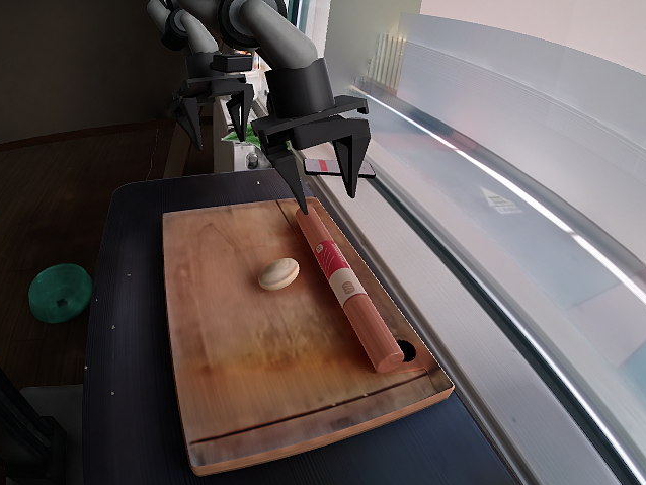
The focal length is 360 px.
the smartphone seen at (316, 170) depth (from camera): 76 centimetres
closer to camera (the wooden rolling pin seen at (336, 273) vs the spot at pixel (536, 474)): the spot at pixel (536, 474)
range the smartphone seen at (316, 170) to the wooden rolling pin seen at (336, 273): 38 centimetres
the spot at pixel (238, 386) camera depth: 32 centimetres
estimated depth of the spot at pixel (432, 280): 51 centimetres
the spot at pixel (326, 325) z-depth: 39 centimetres
